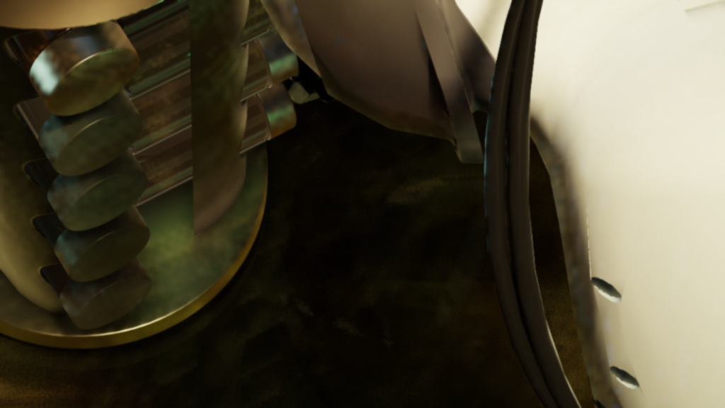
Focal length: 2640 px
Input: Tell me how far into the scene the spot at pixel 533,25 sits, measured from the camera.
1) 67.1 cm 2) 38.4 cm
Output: 1) 67.1 cm
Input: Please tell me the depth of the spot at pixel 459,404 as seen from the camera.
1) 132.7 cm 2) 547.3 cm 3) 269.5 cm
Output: 1) 132.7 cm
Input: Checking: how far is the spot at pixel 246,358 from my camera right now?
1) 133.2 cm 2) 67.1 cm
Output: 1) 133.2 cm
